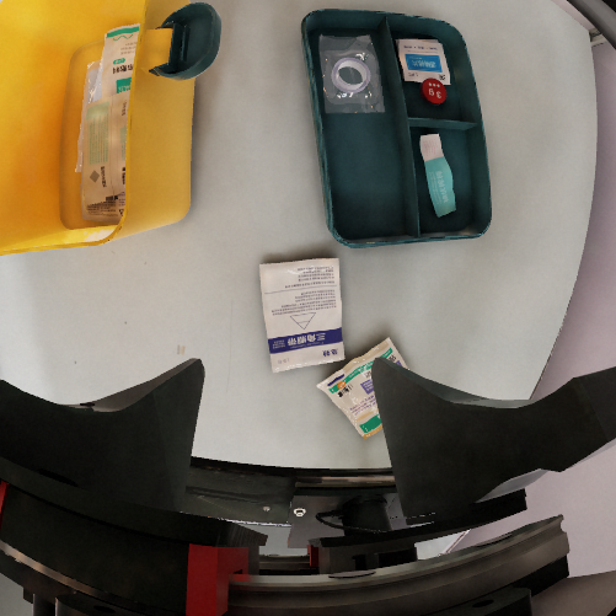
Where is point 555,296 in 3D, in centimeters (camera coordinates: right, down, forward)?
(32.2, -1.3, 30.8)

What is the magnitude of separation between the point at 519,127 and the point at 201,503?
0.623 meters

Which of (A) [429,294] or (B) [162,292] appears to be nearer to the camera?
(B) [162,292]

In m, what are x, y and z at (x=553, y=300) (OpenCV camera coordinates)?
(0.321, -0.008, 0.310)

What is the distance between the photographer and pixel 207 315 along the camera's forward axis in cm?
27.6

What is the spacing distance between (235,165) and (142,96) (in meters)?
0.123

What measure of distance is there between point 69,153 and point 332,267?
284mm

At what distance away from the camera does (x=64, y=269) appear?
24.6 cm

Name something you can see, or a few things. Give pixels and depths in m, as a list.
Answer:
- clear plastic bag (344,80): 0.203 m
- dark teal divided tray (358,208): 0.255 m
- yellow medicine kit box (21,145): 0.150 m
- small teal white packet (442,192): 0.249 m

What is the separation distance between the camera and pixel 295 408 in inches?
12.53

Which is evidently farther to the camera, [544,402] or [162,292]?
[162,292]

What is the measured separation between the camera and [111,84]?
0.172 m

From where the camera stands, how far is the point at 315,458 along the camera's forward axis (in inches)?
13.61

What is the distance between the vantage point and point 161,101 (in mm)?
143

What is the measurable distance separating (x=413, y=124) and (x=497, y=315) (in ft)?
0.735

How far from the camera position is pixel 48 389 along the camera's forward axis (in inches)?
11.35

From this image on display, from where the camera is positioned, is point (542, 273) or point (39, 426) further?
point (542, 273)

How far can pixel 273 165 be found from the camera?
0.239 m
